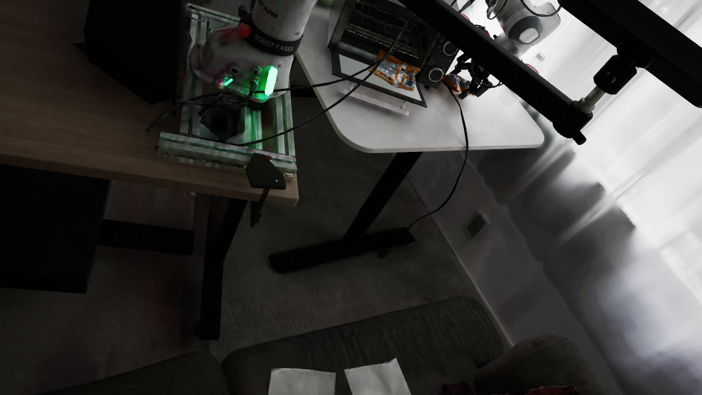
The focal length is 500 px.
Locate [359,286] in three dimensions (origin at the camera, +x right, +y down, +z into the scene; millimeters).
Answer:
(32, 339, 1914)

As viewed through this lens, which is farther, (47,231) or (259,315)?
(259,315)

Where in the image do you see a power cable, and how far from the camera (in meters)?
(404, 231), 1.695 meters

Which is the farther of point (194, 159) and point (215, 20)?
point (215, 20)

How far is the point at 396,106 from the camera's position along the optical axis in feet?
4.49

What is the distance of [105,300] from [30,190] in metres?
0.38

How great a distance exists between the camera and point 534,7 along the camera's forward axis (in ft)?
4.38

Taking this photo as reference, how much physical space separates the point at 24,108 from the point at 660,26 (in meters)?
0.99

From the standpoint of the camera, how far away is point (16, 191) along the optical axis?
1376 mm

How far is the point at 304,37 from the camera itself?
145.9cm

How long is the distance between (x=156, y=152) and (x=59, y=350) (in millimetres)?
768

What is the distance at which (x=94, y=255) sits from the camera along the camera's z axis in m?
1.41

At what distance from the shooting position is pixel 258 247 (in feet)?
6.05

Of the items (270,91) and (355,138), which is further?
(355,138)

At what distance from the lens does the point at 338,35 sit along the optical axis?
4.628 ft

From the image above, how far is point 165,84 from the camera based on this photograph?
3.152 feet

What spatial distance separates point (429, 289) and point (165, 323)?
3.336 ft

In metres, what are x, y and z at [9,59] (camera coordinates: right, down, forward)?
(-0.663, -0.267, 0.977)
